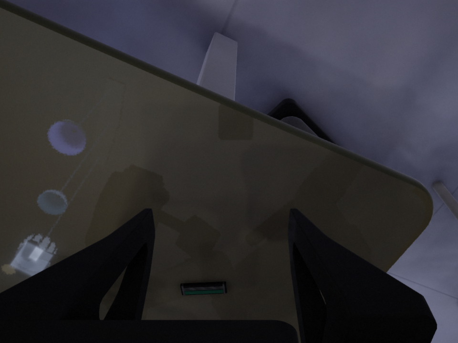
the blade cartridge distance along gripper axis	0.100 m.
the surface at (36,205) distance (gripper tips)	0.195 m.
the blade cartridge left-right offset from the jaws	Left: 0.028 m.
